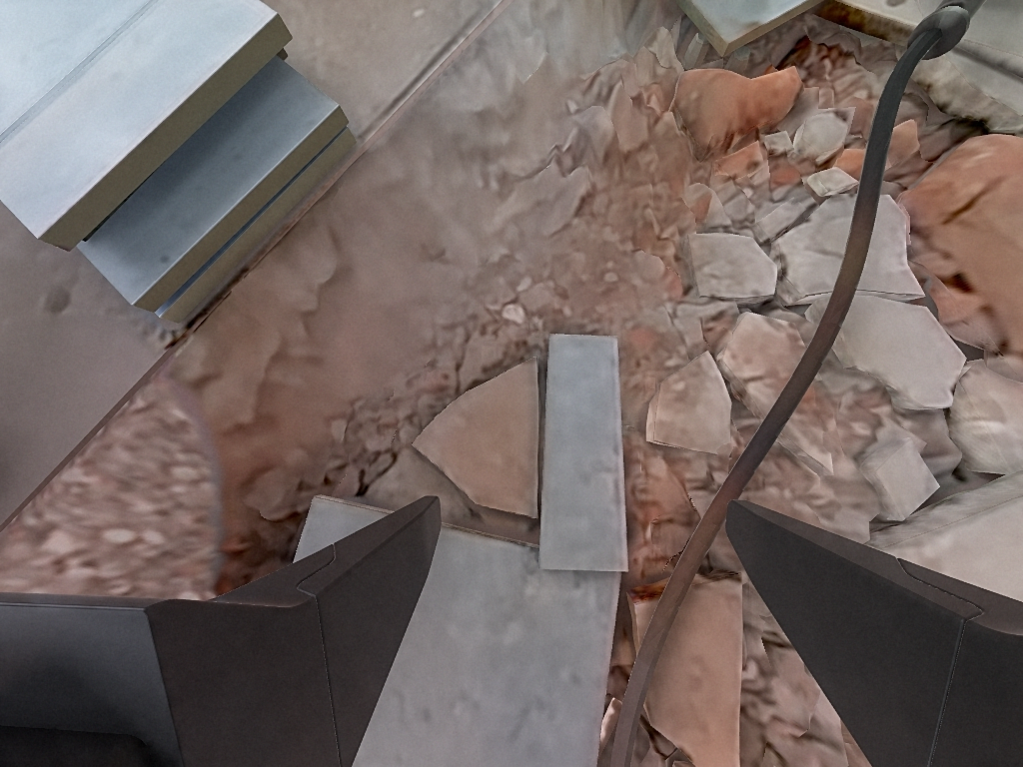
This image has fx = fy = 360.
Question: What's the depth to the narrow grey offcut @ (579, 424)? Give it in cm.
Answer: About 15.0 cm.

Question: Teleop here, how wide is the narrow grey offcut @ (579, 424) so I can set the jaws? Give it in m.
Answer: About 0.033 m.

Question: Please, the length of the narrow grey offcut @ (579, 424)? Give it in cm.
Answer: About 9.6 cm.

